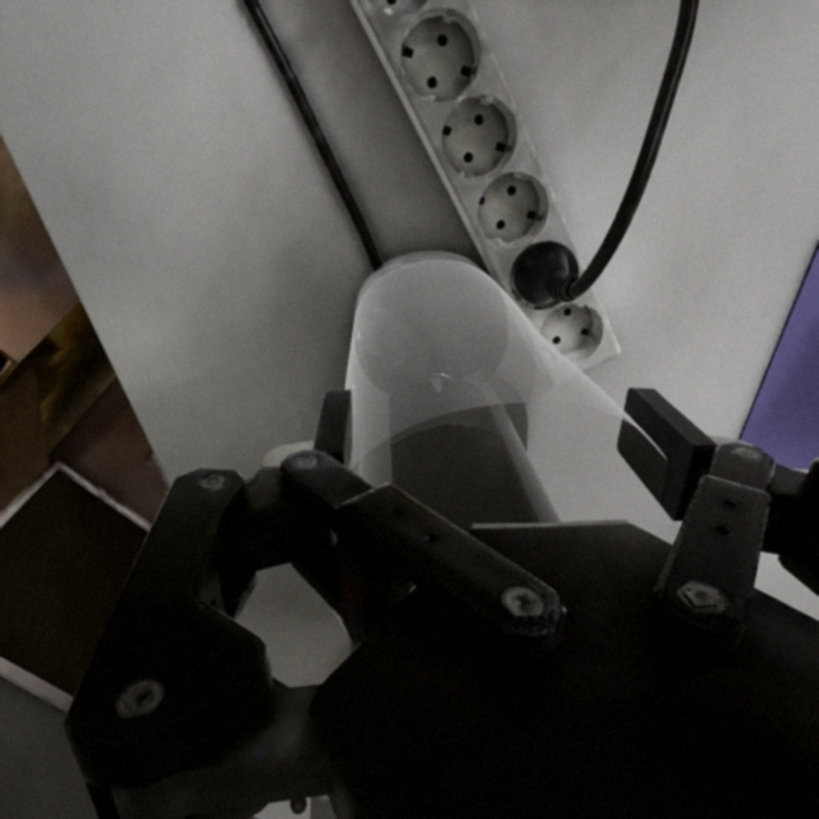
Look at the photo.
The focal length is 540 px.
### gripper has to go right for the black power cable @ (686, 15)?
yep

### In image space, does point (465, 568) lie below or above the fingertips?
below

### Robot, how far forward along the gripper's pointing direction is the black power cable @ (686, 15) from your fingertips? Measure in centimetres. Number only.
9.6

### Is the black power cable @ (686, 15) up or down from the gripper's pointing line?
up

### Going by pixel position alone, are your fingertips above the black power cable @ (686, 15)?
nope

